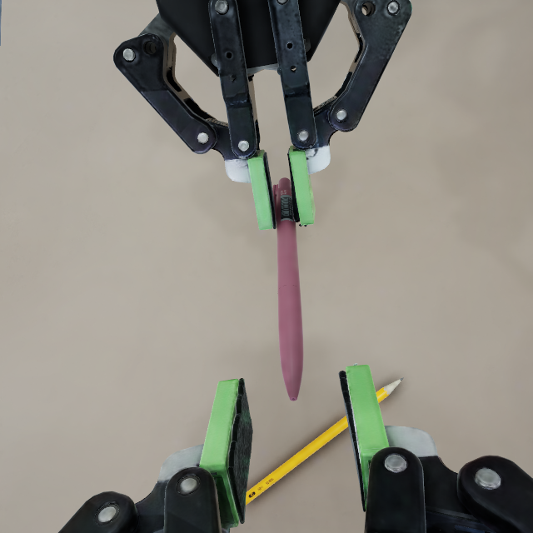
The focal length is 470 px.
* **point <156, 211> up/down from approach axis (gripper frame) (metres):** down: 0.02
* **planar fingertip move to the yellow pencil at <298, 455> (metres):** right: 0.01, then down: 0.18
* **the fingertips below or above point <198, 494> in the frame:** above
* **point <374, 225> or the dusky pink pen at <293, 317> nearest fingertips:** dusky pink pen at <293, 317>
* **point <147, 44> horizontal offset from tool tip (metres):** left: 0.07
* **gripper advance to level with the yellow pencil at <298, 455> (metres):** 0.16
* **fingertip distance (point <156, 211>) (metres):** 0.32
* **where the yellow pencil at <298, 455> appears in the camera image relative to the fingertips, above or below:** below
